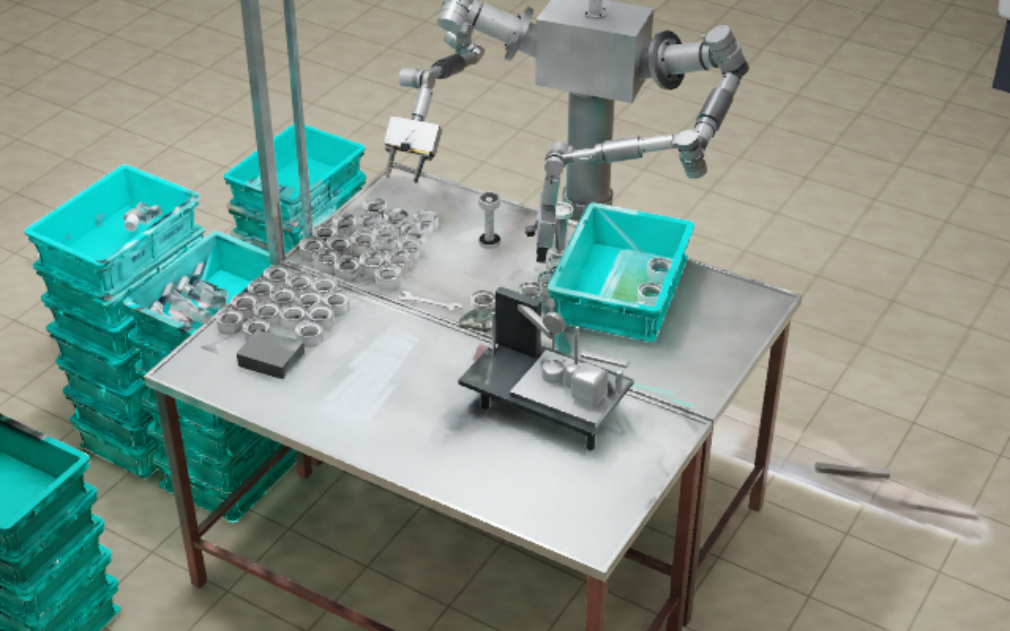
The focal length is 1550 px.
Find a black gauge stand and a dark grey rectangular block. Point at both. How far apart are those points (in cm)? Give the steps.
Black gauge stand: at (513, 380), depth: about 399.0 cm
Dark grey rectangular block: at (280, 352), depth: about 414.6 cm
Offset in the image plane: about 62.9 cm
Depth offset = 414.6 - 399.0 = 15.6 cm
Straight-line distance = sqrt(offset in the image plane^2 + depth offset^2) = sqrt(62.9^2 + 15.6^2) = 64.8 cm
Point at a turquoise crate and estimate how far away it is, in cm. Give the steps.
Location: (609, 278)
Edges: (560, 258), (678, 283)
Span in the image = sqrt((678 - 560)^2 + (283 - 258)^2) = 121 px
Actual span: about 36.1 cm
Distance = focal length * actual span / span in the image = 1550 * 36.1 / 121 = 462.4 cm
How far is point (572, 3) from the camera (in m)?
4.437
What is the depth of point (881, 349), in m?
5.521
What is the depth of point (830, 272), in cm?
587.7
